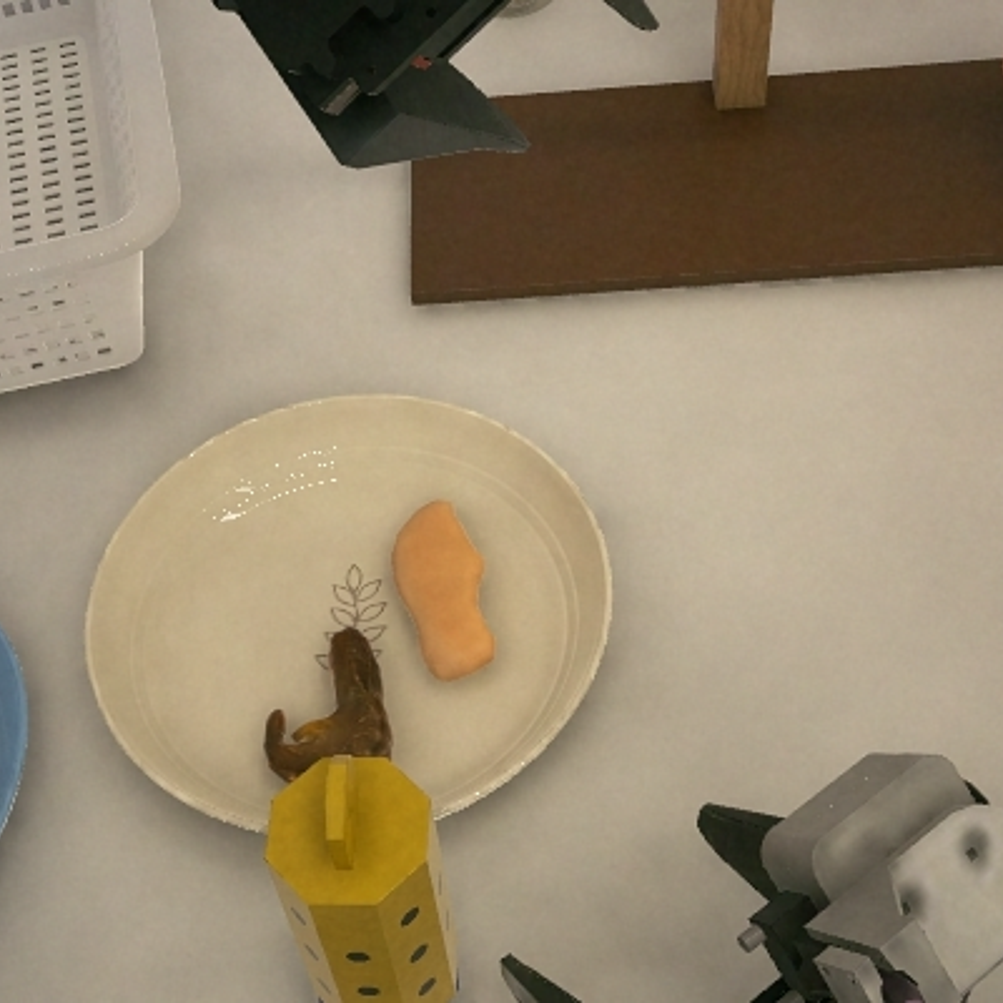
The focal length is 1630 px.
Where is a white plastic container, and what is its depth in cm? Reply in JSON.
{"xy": [151, 169], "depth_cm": 66.7}
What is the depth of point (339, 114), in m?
0.414
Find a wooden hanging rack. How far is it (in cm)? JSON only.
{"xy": [585, 171], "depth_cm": 79.1}
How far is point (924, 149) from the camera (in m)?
0.780
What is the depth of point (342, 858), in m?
0.448
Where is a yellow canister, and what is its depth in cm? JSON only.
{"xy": [352, 836], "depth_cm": 45.3}
